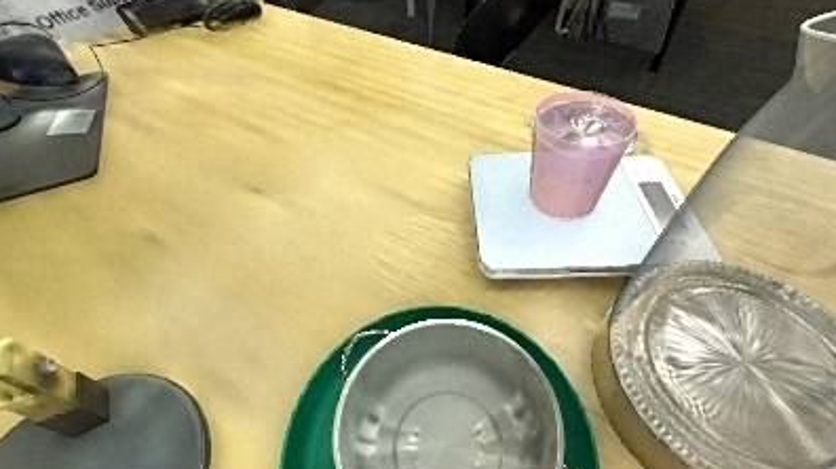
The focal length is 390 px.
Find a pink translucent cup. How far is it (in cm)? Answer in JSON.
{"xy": [575, 123], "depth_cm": 33.7}
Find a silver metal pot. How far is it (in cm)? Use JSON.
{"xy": [452, 391], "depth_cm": 27.0}
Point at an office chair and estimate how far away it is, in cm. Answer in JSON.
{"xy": [488, 22], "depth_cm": 79.2}
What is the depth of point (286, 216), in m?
0.391
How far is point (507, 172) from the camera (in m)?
0.385
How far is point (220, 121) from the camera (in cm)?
50.7
